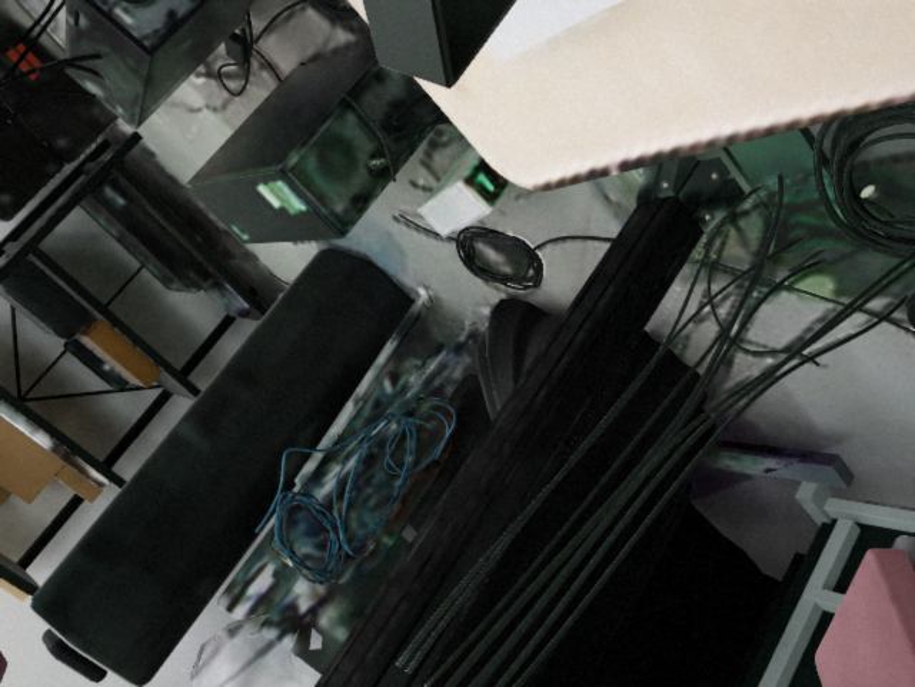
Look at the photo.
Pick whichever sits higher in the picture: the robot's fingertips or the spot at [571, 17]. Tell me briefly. In the picture, the spot at [571, 17] appears higher than the robot's fingertips.
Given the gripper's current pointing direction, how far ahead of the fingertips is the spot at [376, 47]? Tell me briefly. About 88 mm, forward only.
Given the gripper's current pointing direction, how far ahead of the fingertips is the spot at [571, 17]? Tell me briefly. About 317 mm, forward only.
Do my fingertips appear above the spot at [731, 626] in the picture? Yes.
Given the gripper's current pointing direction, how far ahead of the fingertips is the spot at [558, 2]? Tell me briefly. About 318 mm, forward only.
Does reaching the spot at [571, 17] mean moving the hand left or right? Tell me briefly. The answer is right.
